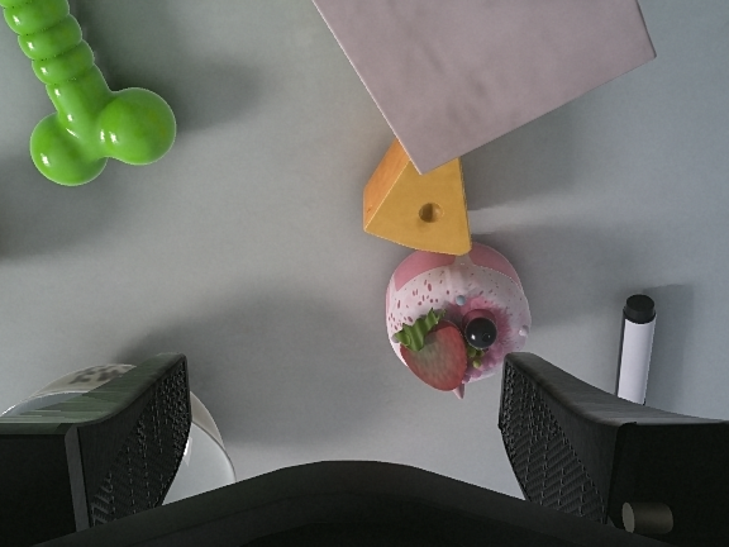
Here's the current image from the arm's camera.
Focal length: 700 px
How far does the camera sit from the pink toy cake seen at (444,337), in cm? Approximately 31.0 centimeters.
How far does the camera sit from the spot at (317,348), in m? Its depth is about 0.379 meters.
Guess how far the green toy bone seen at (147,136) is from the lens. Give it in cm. 26.8 centimeters from the camera.
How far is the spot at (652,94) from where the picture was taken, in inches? It's roughly 11.4 inches from the lens.
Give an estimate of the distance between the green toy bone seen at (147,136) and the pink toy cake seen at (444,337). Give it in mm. 151 millimeters or so.
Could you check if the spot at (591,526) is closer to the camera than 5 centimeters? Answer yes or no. no
